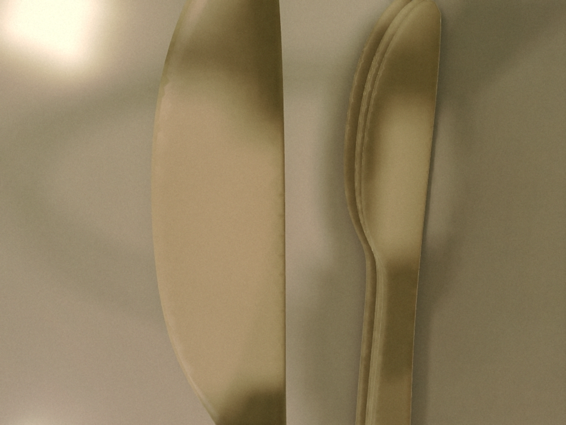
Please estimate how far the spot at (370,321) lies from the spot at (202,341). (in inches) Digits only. 3.4
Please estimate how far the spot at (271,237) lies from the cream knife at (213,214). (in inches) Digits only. 0.3
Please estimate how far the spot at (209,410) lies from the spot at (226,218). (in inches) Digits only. 1.2
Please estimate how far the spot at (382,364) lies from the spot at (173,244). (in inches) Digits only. 3.8
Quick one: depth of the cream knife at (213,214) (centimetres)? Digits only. 6.0
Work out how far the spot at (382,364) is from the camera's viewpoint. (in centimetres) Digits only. 13.8
